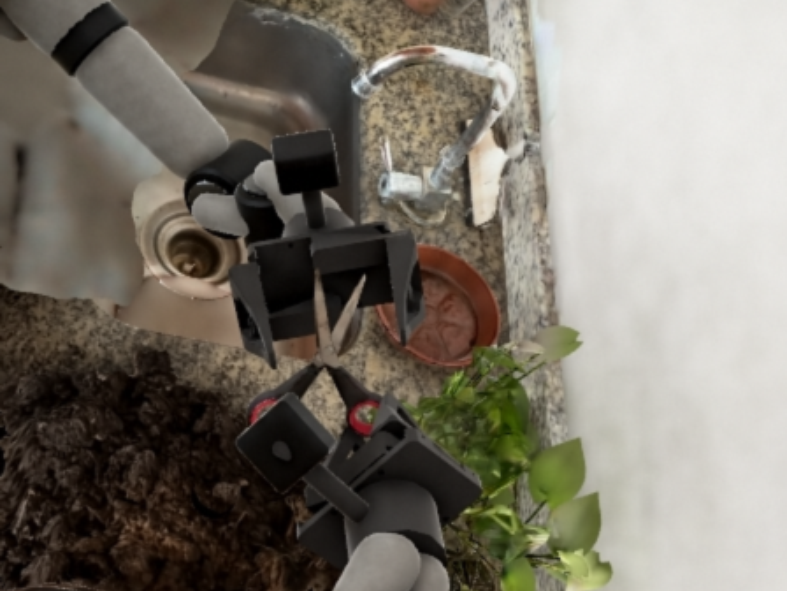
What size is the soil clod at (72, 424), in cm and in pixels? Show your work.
True span ≈ 4.4 cm
Endpoints: (49, 436), (98, 412)
Span in pixels = √((98 - 49)² + (436 - 412)²) = 55 px
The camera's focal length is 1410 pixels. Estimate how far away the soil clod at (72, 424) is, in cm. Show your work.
Distance from the camera = focal length · true span / span in pixels = 1410 · 4.4 / 55 = 112.8 cm
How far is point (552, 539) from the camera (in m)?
1.177
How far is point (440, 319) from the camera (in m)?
1.446
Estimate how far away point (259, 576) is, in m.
1.166
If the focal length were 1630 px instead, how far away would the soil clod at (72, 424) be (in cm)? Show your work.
Distance from the camera = focal length · true span / span in pixels = 1630 · 4.4 / 55 = 130.4 cm
